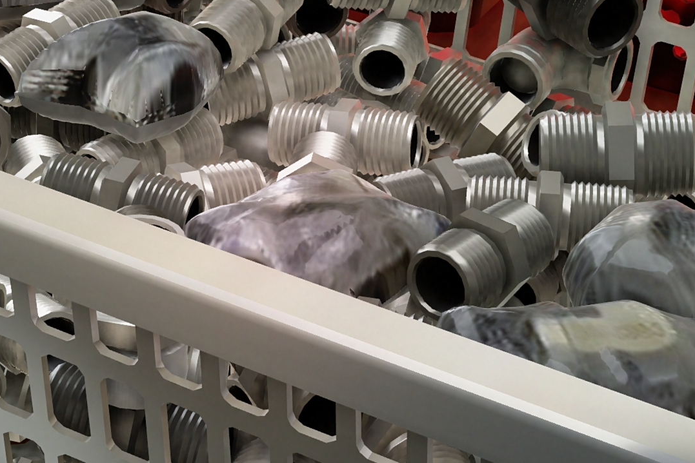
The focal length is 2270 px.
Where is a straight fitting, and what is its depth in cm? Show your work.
Location: (475, 258)
Opposite edges: (450, 224), (511, 297)
Size in pixels = sqrt((511 - 450)^2 + (297 - 224)^2) = 95 px
True size: about 2.3 cm
Depth = focal length * true size / size in pixels = 2270 * 2.3 / 95 = 55.0 cm
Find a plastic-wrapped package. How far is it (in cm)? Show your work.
Location: (119, 84)
Opposite edges: (44, 49), (210, 97)
Size in pixels = sqrt((210 - 44)^2 + (97 - 49)^2) = 173 px
True size: about 4.9 cm
Depth = focal length * true size / size in pixels = 2270 * 4.9 / 173 = 64.3 cm
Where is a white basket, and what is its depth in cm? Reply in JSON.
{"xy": [407, 379], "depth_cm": 42.1}
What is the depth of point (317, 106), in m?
0.66
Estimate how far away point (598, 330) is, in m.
0.51
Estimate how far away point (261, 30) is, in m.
0.67
